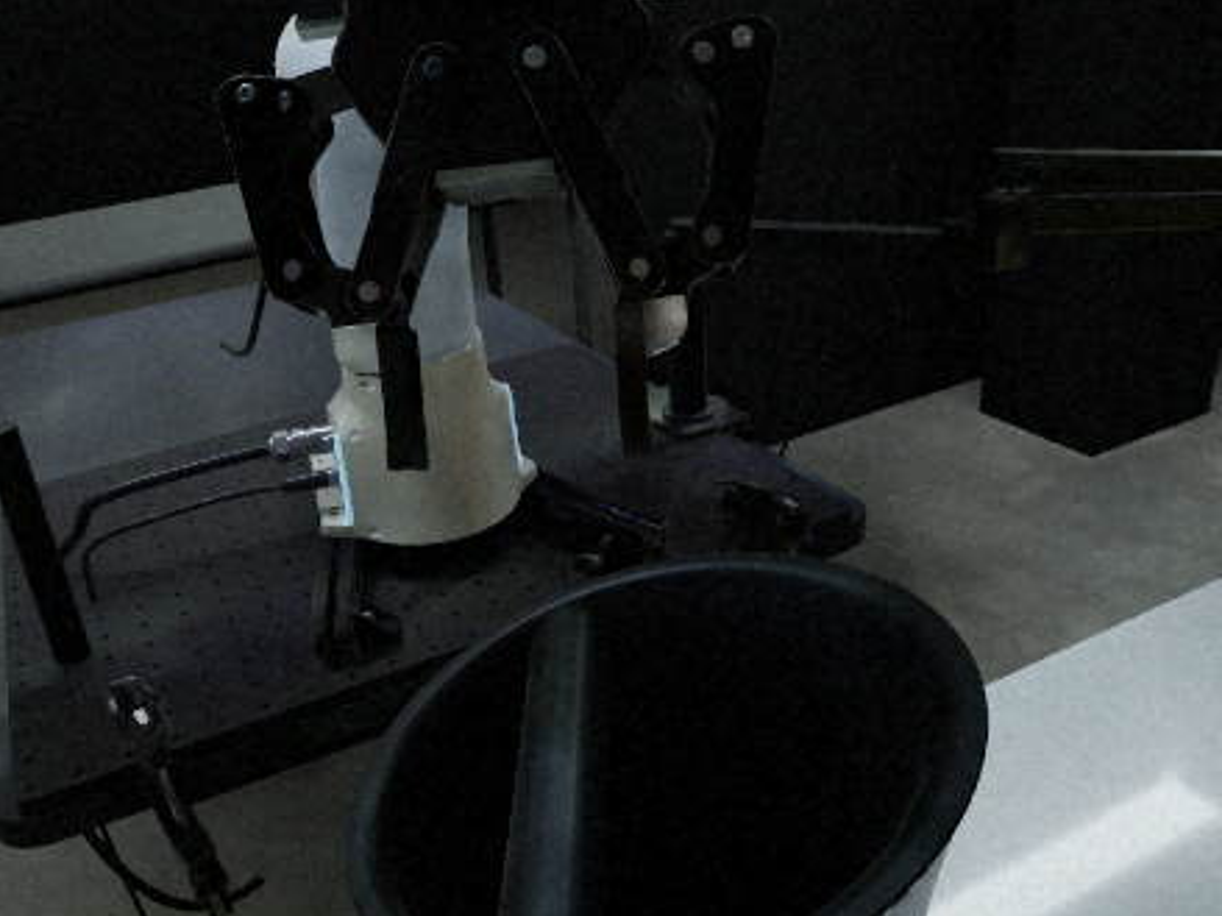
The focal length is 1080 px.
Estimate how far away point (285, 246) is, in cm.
26.6
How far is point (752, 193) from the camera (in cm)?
25.3
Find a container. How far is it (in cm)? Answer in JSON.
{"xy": [825, 744], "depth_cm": 33.5}
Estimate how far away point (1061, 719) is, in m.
0.508
